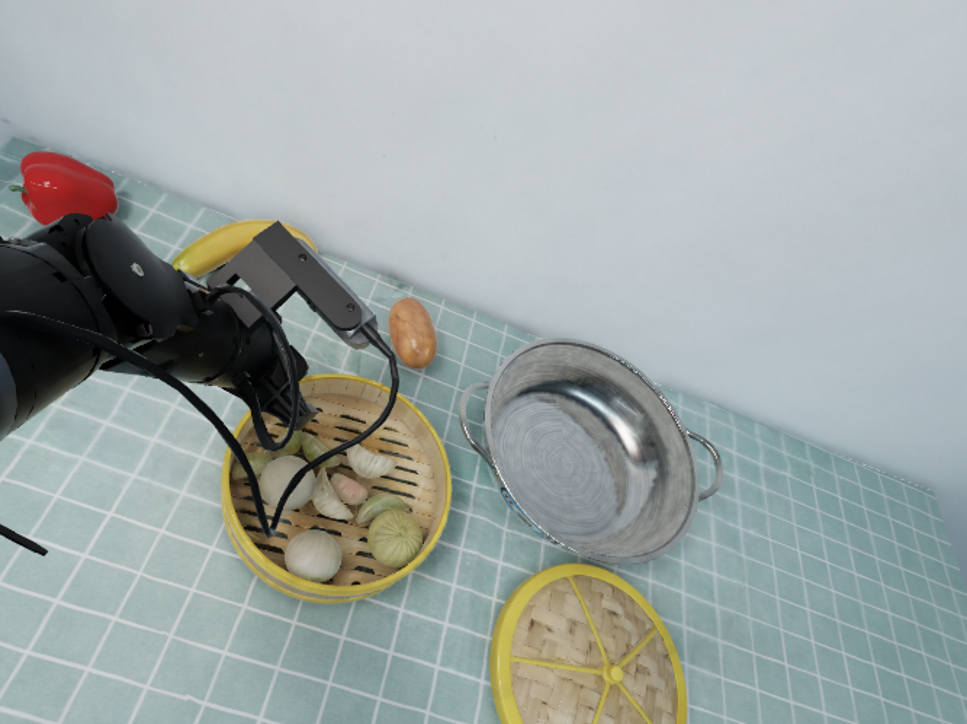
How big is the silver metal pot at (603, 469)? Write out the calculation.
True span ≈ 27.4 cm
Opposite edges: (502, 362), (676, 545)
Span in pixels = sqrt((676 - 502)^2 + (545 - 362)^2) = 253 px
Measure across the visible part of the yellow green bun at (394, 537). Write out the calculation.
True span ≈ 5.2 cm
Opposite edges: (394, 510), (394, 567)
Span in pixels = 567 - 510 = 57 px
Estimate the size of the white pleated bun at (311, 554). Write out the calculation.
True span ≈ 4.9 cm
Opposite edges: (287, 546), (340, 564)
Span in pixels = sqrt((340 - 287)^2 + (564 - 546)^2) = 56 px
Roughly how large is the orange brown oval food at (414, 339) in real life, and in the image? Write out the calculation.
True span ≈ 9.0 cm
Opposite edges: (401, 299), (424, 368)
Span in pixels = sqrt((424 - 401)^2 + (368 - 299)^2) = 73 px
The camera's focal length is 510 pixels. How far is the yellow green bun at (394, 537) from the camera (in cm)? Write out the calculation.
Depth = focal length * true span / span in pixels = 510 * 5.2 / 57 = 46.5 cm
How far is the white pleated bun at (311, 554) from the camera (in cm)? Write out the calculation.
Depth = focal length * true span / span in pixels = 510 * 4.9 / 56 = 44.6 cm
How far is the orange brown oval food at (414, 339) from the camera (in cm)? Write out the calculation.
Depth = focal length * true span / span in pixels = 510 * 9.0 / 73 = 62.9 cm
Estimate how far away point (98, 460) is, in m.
0.479
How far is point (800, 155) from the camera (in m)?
0.462
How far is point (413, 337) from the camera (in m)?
0.590
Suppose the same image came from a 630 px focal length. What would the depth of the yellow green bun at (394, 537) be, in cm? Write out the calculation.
Depth = focal length * true span / span in pixels = 630 * 5.2 / 57 = 57.5 cm
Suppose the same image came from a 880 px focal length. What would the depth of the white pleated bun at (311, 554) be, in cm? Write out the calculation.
Depth = focal length * true span / span in pixels = 880 * 4.9 / 56 = 77.0 cm
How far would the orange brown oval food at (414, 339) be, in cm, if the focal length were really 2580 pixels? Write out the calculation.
Depth = focal length * true span / span in pixels = 2580 * 9.0 / 73 = 318.1 cm
